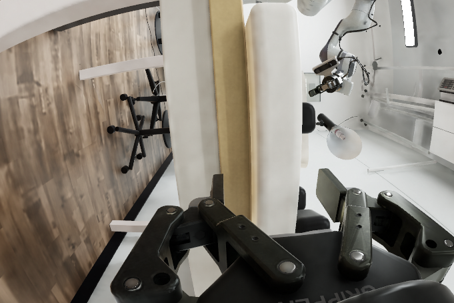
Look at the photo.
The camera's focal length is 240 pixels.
Right now, the spot at (169,21) is 155 millimetres from the gripper tips.
In the plane perpendicular to the gripper's axis, the tool must move to align with the spot at (37,11) by 224 millimetres left and 156 millimetres up.
For the fingertips to be even with the spot at (37,11), the arm must advance 50 millimetres.
